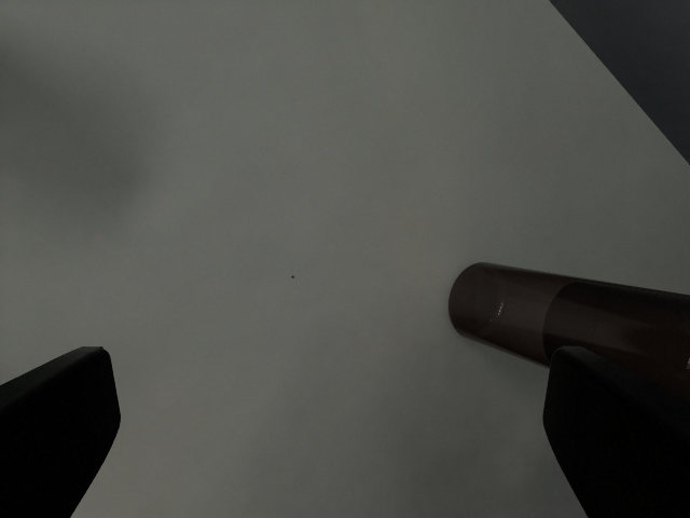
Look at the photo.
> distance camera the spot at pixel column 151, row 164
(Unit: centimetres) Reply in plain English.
Roughly 26.6 centimetres from the viewpoint.
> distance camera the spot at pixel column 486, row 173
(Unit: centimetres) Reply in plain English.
Roughly 39.3 centimetres from the viewpoint.
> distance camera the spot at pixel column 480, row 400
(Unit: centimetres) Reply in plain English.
Roughly 42.2 centimetres from the viewpoint.
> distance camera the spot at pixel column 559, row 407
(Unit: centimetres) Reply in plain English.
Roughly 10.5 centimetres from the viewpoint.
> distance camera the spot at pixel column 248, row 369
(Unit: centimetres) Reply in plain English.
Roughly 30.9 centimetres from the viewpoint.
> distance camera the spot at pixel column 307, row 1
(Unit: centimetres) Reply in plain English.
Roughly 30.0 centimetres from the viewpoint.
